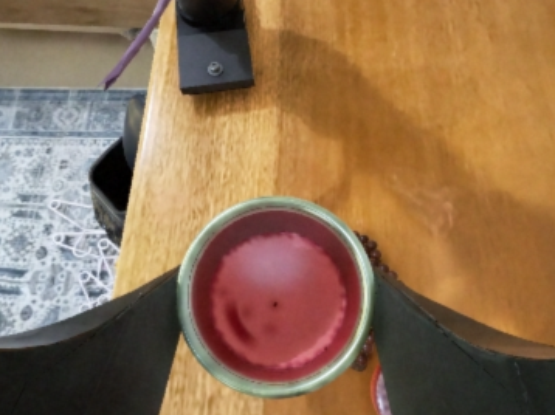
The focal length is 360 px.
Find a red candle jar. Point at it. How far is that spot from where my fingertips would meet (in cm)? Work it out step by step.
Where the fingertips would meet: at (276, 263), depth: about 14.4 cm
Red candle jar: at (309, 318), depth: about 18.6 cm
Forward = object depth - fingertip depth = 18.6 - 14.4 = 4.2 cm
Right of the fingertips: about 1.7 cm
Down from the fingertips: about 3.5 cm
Total distance = sqrt(forward^2 + right^2 + down^2) = sqrt(4.2^2 + 1.7^2 + 3.5^2) = 5.7 cm
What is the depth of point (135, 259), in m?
0.321
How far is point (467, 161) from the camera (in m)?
0.344
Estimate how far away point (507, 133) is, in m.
0.352
